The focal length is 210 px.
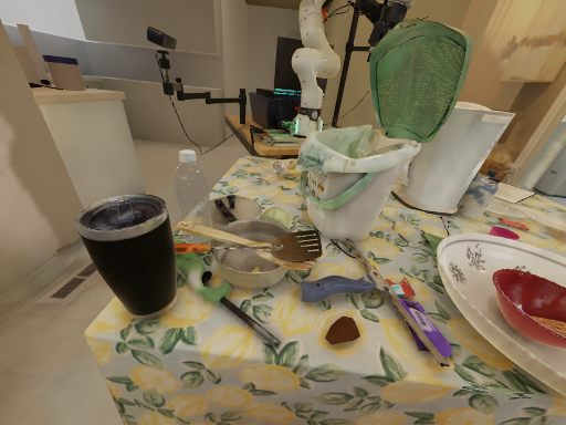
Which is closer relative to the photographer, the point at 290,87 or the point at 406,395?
the point at 406,395

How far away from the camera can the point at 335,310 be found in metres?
0.353

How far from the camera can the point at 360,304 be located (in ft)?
1.205

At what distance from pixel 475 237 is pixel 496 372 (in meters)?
0.267

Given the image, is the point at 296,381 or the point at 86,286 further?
the point at 86,286

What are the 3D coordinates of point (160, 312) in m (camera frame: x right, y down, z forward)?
(-0.177, 0.145, 0.311)

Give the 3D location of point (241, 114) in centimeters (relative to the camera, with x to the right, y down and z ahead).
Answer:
(-25.9, -61.1, 133.6)

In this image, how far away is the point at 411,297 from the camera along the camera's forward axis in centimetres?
39.2

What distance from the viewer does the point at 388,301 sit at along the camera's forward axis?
37.9 cm

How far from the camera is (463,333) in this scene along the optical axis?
1.112ft

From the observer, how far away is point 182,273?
0.370 meters

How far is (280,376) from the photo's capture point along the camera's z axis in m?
0.298

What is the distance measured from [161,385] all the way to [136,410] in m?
0.110

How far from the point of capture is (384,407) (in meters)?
0.315

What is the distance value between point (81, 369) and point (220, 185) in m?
0.966

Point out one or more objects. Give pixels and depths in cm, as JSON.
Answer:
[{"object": "plastic water bottle", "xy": [195, 205], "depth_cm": 41.0}, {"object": "red bowl", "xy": [523, 294], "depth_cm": 38.0}, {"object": "bin liner bag", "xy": [315, 154], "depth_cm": 44.6}, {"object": "utensil", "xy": [370, 281], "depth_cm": 36.8}, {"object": "black tumbler", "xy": [128, 228], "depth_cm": 22.3}]

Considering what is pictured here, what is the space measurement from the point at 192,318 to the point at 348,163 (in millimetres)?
361

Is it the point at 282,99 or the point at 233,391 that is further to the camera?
the point at 282,99
